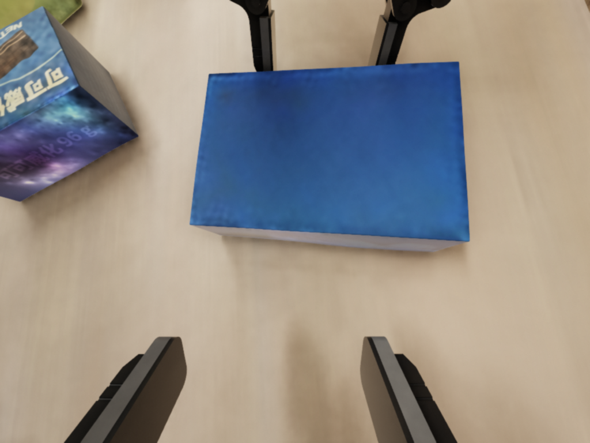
**Report the depth value at the surface at (x=216, y=345). Measure in centimetres. Number only.**
16.7

**Say the depth of the blue box @ (x=331, y=181). Measure in centimetres. Number only.**
13.5

**Is the surface at (x=55, y=420) located more distant from the camera compared to the surface at (x=519, y=323)? Yes or no?**
Yes

